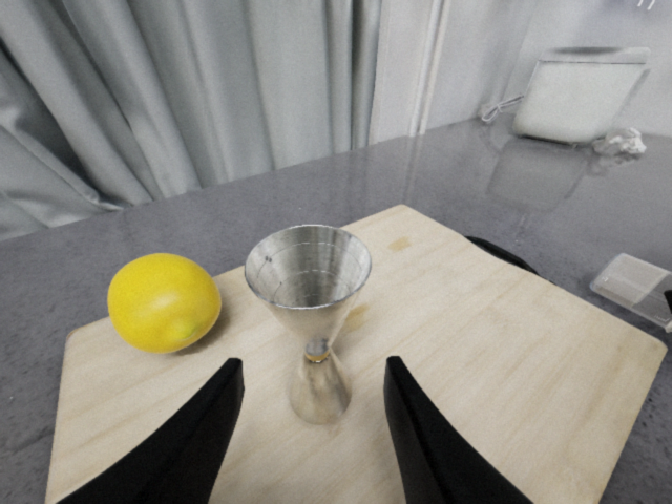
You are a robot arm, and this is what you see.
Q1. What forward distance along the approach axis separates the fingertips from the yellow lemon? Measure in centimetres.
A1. ~4.2 centimeters

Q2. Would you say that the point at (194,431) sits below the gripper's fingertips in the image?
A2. Yes

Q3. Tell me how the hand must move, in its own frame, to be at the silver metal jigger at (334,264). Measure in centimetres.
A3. 0.9 centimeters right, 4.4 centimeters up and 2.0 centimeters forward

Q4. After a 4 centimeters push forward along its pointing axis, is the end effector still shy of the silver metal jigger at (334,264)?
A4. No

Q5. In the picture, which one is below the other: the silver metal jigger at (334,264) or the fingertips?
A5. The fingertips

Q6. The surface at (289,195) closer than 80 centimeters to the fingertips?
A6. Yes

